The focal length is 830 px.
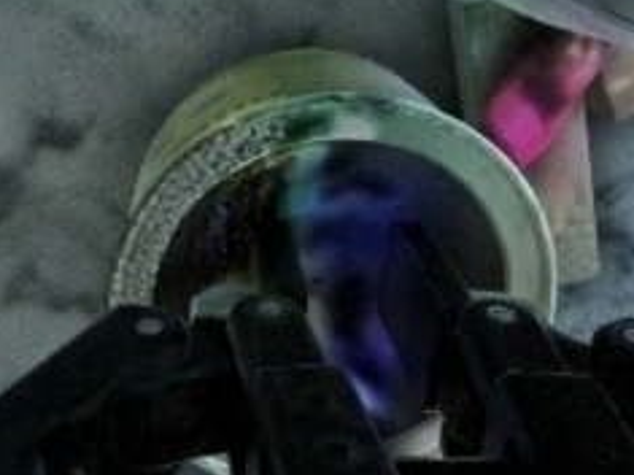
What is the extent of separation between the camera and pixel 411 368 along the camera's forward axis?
155 mm

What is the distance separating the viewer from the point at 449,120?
0.150 m

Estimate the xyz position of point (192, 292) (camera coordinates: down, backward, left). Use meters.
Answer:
(0.011, -0.166, 0.026)

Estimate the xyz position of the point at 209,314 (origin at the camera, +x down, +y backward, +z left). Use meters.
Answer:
(0.012, -0.134, 0.018)

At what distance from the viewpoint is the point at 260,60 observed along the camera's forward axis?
0.192 m

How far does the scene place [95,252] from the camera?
0.216 metres

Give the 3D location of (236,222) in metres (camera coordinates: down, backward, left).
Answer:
(-0.003, -0.163, 0.017)

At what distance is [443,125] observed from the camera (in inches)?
6.01

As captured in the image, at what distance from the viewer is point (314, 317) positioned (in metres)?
0.181

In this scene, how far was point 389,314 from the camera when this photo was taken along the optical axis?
0.170 meters

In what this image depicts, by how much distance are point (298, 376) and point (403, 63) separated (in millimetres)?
123

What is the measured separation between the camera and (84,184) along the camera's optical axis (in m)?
0.208

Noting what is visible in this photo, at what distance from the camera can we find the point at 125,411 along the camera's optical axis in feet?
0.388
